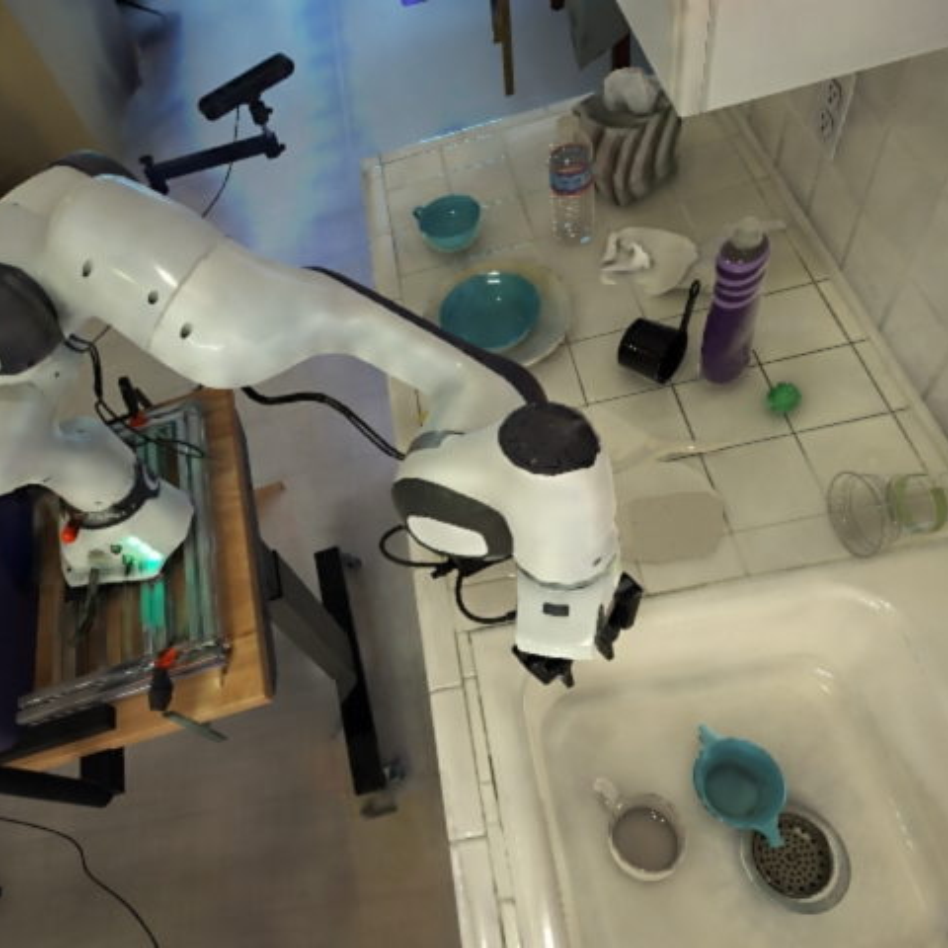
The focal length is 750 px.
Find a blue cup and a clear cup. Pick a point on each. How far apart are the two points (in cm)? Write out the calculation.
Blue cup: pixel (751, 800), depth ≈ 89.5 cm
Clear cup: pixel (862, 504), depth ≈ 82.9 cm
Gap across the image ≈ 37.0 cm
Depth gap = 89.5 - 82.9 = 6.6 cm
Total distance = √(gap across the image² + depth gap²) = √(37.0² + 6.6²) = 37.6 cm
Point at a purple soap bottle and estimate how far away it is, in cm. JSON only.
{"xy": [747, 281], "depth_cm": 81.2}
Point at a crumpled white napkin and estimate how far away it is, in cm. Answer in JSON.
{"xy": [646, 261], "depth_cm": 107.3}
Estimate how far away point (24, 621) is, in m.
1.149
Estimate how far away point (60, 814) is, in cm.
185.2
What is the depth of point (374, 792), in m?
1.693
